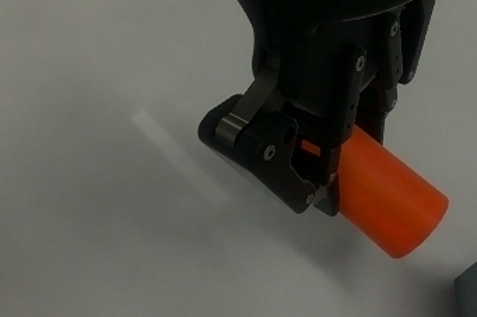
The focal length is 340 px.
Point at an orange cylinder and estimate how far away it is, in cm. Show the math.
Position in the image: (374, 187)
Endpoints: (355, 226), (405, 163)
Apparent span = √((405 - 355)² + (226 - 163)²) = 80 px
Physical span ≈ 4.4 cm
Distance from the camera = focal length · physical span / apparent span = 340 · 4.4 / 80 = 18.7 cm
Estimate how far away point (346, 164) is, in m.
0.179
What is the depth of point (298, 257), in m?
0.246
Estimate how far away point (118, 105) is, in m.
0.356
